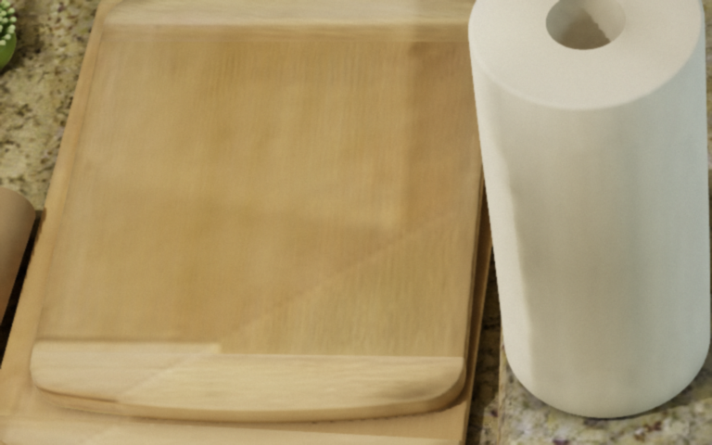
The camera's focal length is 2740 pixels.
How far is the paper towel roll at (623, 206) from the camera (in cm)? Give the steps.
Real size ≈ 12.3 cm
Edges: (488, 210), (709, 205)
Apparent size = √((709 − 488)² + (210 − 205)²) = 221 px
Depth = focal length × real size ÷ apparent size = 2740 × 12.3 ÷ 221 = 152.5 cm
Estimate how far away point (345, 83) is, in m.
1.926
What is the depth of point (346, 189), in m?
1.864
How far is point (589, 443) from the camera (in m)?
1.612
